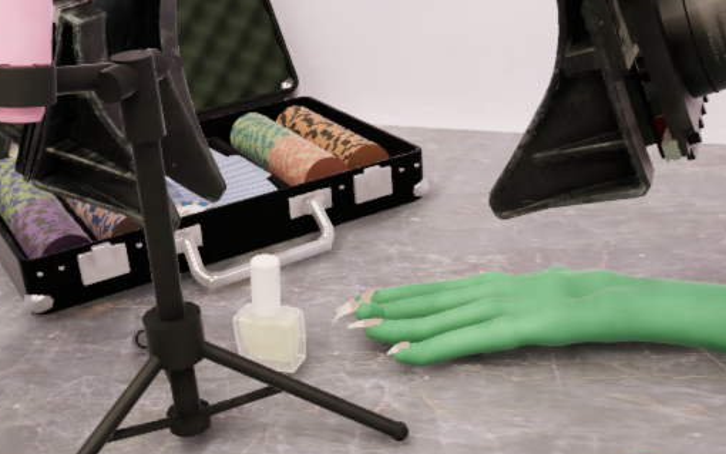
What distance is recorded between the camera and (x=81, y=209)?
0.719 metres

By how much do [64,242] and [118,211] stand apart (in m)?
0.124

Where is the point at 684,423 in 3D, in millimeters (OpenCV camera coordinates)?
(156, 95, 493)

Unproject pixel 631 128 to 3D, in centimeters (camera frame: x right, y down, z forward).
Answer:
(11.6, -4.3, 43.9)

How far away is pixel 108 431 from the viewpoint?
18.11 inches

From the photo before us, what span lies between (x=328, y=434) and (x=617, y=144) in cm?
20.1

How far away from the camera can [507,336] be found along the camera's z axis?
0.538 m

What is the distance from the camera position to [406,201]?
0.761 m

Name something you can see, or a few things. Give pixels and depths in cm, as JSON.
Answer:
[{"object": "black tripod stand", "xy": [181, 332], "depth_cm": 46.9}]

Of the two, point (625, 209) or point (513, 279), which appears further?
point (625, 209)

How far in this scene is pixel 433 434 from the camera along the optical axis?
500mm

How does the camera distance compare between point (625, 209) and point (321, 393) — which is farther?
point (625, 209)

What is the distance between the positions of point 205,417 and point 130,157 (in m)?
0.137

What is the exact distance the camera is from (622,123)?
43.3 centimetres

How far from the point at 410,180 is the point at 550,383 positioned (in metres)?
0.259

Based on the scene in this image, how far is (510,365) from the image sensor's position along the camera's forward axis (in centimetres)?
55.2

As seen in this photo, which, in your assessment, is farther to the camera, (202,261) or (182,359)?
(202,261)

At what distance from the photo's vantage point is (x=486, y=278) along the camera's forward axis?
585 millimetres
